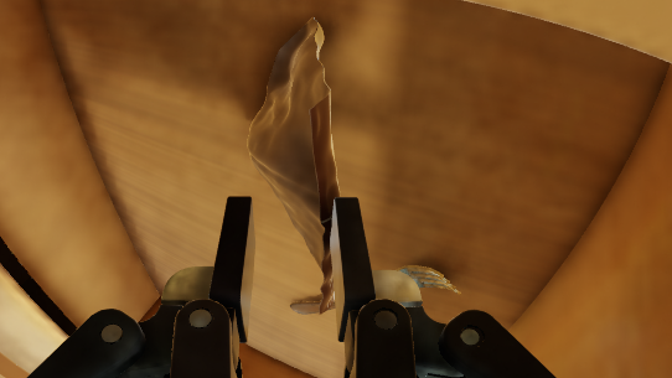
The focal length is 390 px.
<question>How far forward is the snack packet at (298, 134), measured from the fingertips along where the gripper points (centimetres)? Digits only.</question>
<answer>2.8</answer>
<question>How should I move — left/right, up/down — so the gripper aims at the snack packet (centimetres)?</question>
<answer>right: 0.2 / up: 1.6</answer>
<question>Quick one: fingertip distance to the point at (372, 264) (centimetres)? Digits only.</question>
<answer>13.8</answer>
<question>How far does the point at (9, 165) sit from the gripper fingertips (centimetres)? Digits only.</question>
<answer>27.8</answer>
